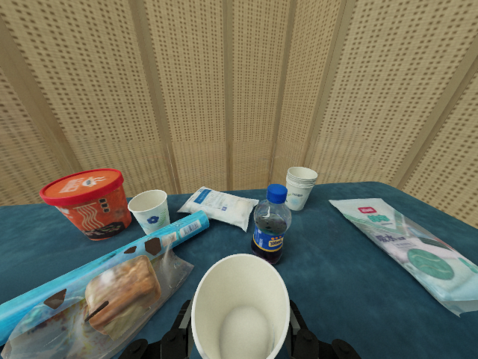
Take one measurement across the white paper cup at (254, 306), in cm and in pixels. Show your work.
True size: about 7.1 cm
Edges: (192, 306), (289, 306)
Size in the image = 289 - 192 = 97 px
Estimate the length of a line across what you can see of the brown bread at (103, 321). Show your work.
True size: about 10.2 cm
Edges: (78, 279), (121, 349)
Size in the image = sqrt((121 - 78)^2 + (349 - 279)^2) = 82 px
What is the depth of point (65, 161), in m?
0.69
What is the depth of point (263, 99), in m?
1.23
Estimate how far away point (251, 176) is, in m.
1.57
